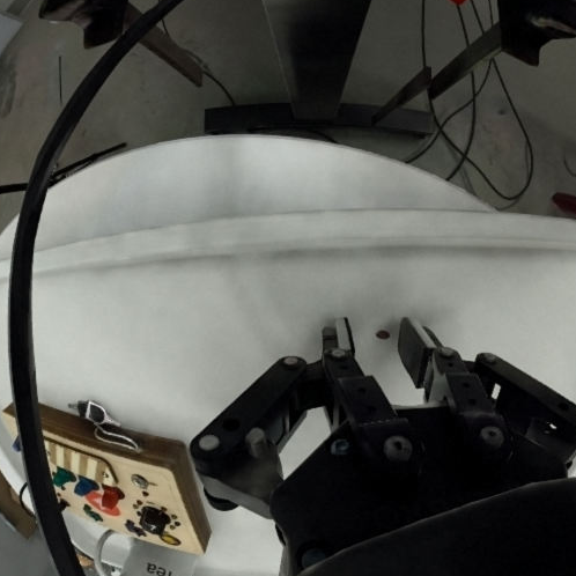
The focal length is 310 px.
I want to know how far the wooden button board at [140, 488] is from the camera.
[a] 12.1 cm
[b] 19.2 cm
[b] 19.2 cm

Is point [429, 448] or point [375, 177] the nearer one?
[a] point [429, 448]
[b] point [375, 177]
[a] point [429, 448]

Identify the one closer to the camera: point [109, 288] or point [418, 237].
[a] point [109, 288]
[b] point [418, 237]
[b] point [418, 237]

what is distance of point [435, 370] to the camera
[a] 10.8 cm
[b] 22.6 cm
[c] 47.4 cm
[a] 10.8 cm

Which is the more faraway one, point [282, 355] or point [196, 523]?
[a] point [196, 523]
[b] point [282, 355]
[a] point [196, 523]

Could you tell me how far apart the wooden button board at [140, 488] and point [418, 237] really are?
[a] 25.8 cm
[b] 42.2 cm
[a] 25.8 cm

